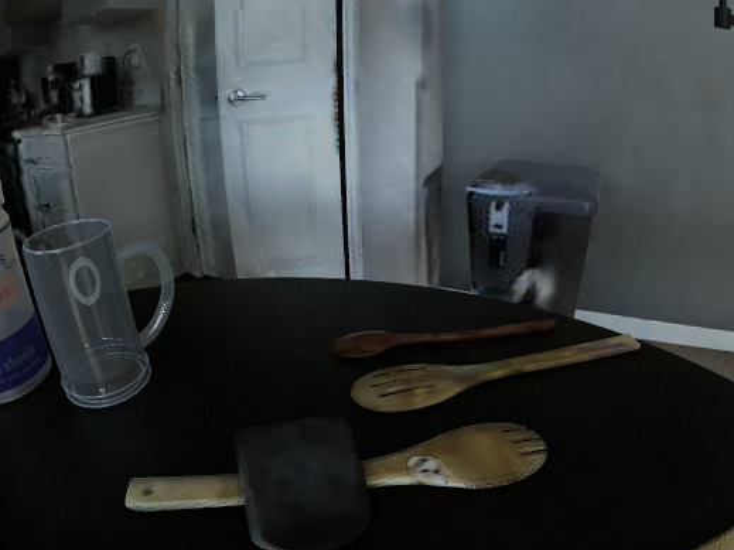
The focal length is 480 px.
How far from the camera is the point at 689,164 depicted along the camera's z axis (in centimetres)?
142.2

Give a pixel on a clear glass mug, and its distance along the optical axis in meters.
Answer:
(84, 347), 0.360 meters

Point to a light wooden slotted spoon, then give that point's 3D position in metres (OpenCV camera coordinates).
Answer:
[406, 375], at (0.033, 0.087, 0.410)

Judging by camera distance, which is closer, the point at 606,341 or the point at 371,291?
the point at 606,341

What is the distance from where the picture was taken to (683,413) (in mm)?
338

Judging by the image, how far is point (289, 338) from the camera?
49.5 cm

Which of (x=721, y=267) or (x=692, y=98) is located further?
(x=721, y=267)

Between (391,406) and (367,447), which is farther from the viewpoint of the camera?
(391,406)

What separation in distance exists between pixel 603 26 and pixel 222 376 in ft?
5.405

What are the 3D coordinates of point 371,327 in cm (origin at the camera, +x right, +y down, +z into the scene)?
(0.4, 5.5, 51.1)

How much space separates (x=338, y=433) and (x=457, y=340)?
189 mm

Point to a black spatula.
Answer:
(317, 480)

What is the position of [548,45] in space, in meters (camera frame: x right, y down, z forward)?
(0.640, -0.815, 1.504)

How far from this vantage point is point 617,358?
1.393 feet

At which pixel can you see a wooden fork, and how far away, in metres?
[423, 464], 0.321 metres

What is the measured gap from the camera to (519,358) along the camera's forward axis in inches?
16.82

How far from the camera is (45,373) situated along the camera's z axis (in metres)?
0.416

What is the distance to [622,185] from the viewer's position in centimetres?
157.4

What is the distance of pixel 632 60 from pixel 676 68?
16.3 centimetres

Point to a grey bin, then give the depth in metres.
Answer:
[523,255], 1.383 metres

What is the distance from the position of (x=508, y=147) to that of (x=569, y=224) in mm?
566

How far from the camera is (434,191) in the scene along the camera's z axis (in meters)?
1.851
